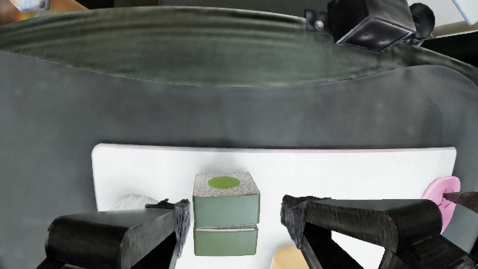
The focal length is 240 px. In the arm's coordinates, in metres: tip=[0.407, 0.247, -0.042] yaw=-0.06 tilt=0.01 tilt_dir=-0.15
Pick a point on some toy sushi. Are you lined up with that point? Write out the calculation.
Toy sushi: at (229, 241)
Going straight down, the gripper lands at: (233, 199)
Offset right in the picture ≈ -0.001 m
Offset up in the picture ≈ -0.029 m
Picture right, in the arm's axes = (cos(yaw), sin(yaw)) = (cos(-0.06), sin(-0.06)) = (0.998, -0.060)
Picture up, in the arm's axes = (-sin(yaw), cos(yaw)) = (0.060, 0.998)
Move = offset right × picture right + offset up × picture up = -0.001 × (0.998, -0.060) + (-0.029) × (0.060, 0.998) = (-0.003, -0.029) m
Target = tip + move = (0.407, 0.247) + (-0.003, -0.029) = (0.404, 0.218) m
Distance to move = √((-0.003)² + (-0.029)²) = 0.029 m
Lined up (within 0.02 m)? 0.029 ≥ 0.02, so no
